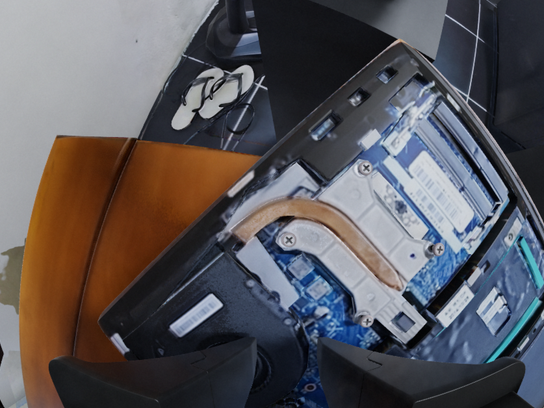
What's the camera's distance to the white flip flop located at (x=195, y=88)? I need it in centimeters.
The white flip flop located at (x=195, y=88) sits about 96.3 cm away.
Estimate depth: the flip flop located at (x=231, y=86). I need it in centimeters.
About 96.0 cm from the camera.
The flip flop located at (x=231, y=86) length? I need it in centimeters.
My estimate is 23.4 cm.
